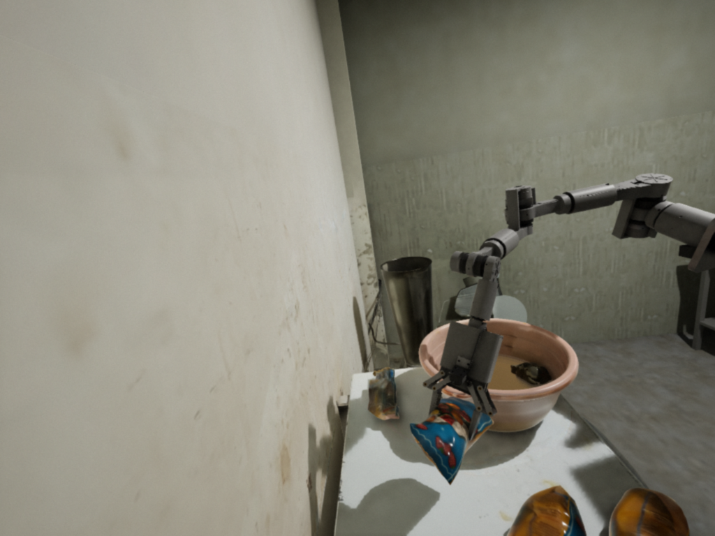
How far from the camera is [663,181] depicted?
2.650 ft

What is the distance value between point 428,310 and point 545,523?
1.289 meters

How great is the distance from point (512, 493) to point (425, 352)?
1.227 feet

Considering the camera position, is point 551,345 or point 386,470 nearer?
point 386,470

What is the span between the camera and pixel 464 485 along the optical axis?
0.698 m

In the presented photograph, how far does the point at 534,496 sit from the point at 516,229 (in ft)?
1.896

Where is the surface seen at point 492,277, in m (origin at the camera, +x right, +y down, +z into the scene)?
(0.269, 0.019, 0.627)

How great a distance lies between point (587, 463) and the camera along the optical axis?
0.703 m

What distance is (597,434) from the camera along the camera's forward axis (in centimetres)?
77.5

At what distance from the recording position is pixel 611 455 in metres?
0.714

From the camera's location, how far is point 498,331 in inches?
41.73

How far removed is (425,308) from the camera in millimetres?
1781

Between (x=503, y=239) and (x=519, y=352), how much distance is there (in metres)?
0.486

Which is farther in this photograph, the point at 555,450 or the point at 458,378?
the point at 555,450

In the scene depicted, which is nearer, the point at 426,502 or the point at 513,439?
the point at 426,502

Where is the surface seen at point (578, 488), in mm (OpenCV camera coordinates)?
(459, 459, 654)

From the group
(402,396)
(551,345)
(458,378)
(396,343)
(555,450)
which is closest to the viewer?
(458,378)

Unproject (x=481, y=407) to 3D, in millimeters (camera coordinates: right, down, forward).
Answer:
(228, 256, 579)

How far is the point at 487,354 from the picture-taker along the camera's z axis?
0.589 m

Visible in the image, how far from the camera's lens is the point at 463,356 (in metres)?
0.613

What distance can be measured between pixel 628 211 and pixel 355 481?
1005 millimetres

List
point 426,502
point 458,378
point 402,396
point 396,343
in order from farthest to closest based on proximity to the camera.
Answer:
point 396,343 > point 402,396 > point 426,502 > point 458,378

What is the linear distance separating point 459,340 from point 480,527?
36.3 cm
